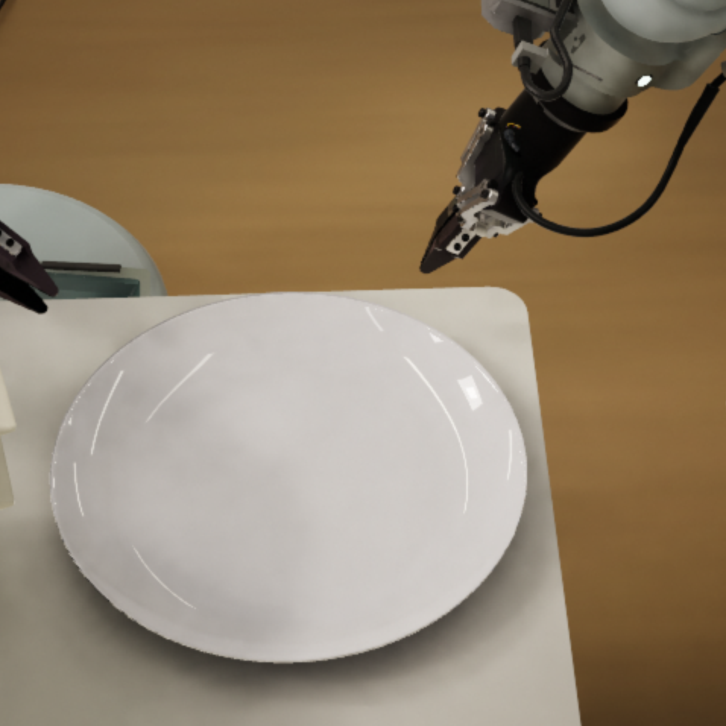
The white plate at (353, 416) sits 1.52 m from the camera.
Between the spot at pixel (166, 690) and the spot at pixel (555, 464), the one closer to the camera is the spot at pixel (166, 690).
A straight line from the spot at pixel (158, 541) to the white plate at (353, 416) would be 0.16 m long.
Of the two, the spot at pixel (717, 363) and the spot at pixel (158, 541), the farther is the spot at pixel (717, 363).
The camera depth at the spot at pixel (409, 296) is 1.60 m.
